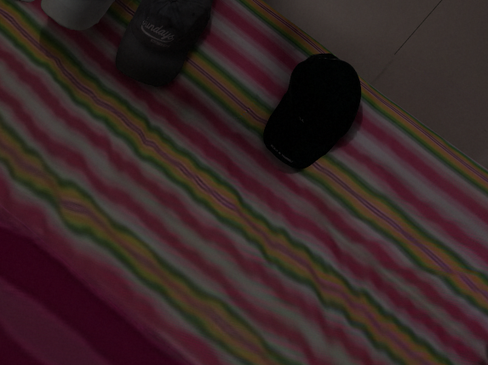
**how big is the dark cap @ column 303, row 119 lengthwise**
The length of the dark cap @ column 303, row 119 is about 0.26 metres.

**Judging by the image, how wide do you think the dark cap @ column 303, row 119 is?**
The real-world width of the dark cap @ column 303, row 119 is close to 0.17 metres.

**Depth reading at the grey cap @ column 155, row 42?**
The range from the camera to the grey cap @ column 155, row 42 is 2.45 metres.

